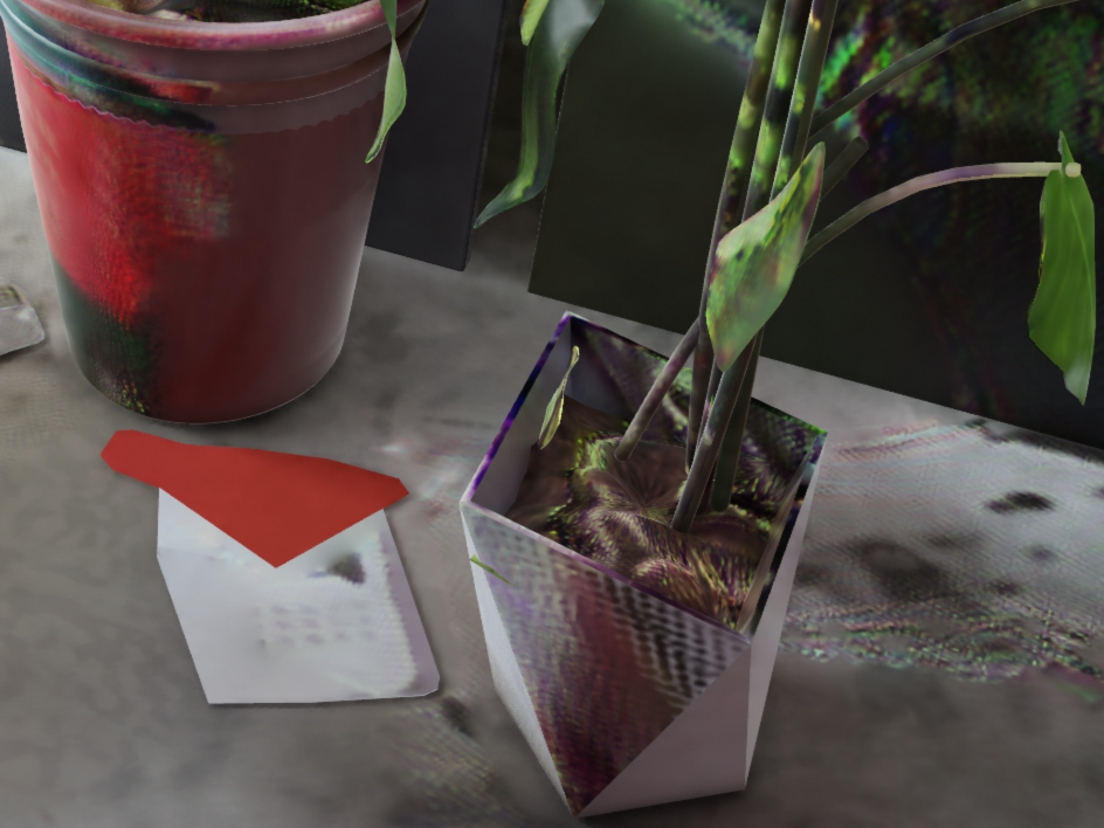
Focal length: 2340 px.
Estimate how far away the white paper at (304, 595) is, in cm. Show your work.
True size ≈ 14.1 cm
Opposite edges: (170, 595), (411, 595)
Size in pixels = 411 - 170 = 241 px
Depth = focal length × true size / size in pixels = 2340 × 14.1 / 241 = 136.9 cm
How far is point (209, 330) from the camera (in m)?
1.383
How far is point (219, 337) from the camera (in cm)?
138.9
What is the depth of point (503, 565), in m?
1.149
